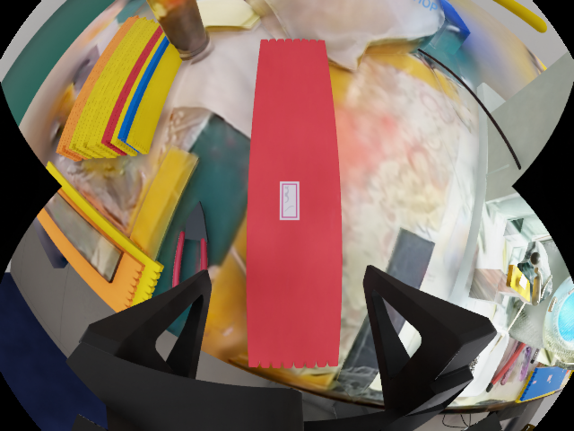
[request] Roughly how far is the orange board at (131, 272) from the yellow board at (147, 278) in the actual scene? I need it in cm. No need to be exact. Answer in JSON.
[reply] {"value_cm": 2}
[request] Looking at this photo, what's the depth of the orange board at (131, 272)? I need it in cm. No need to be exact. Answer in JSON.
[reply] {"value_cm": 20}
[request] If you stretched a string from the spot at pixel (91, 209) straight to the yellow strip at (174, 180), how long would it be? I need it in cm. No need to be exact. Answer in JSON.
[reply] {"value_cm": 14}
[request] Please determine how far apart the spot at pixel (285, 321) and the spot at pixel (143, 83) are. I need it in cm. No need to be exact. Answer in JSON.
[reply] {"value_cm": 30}
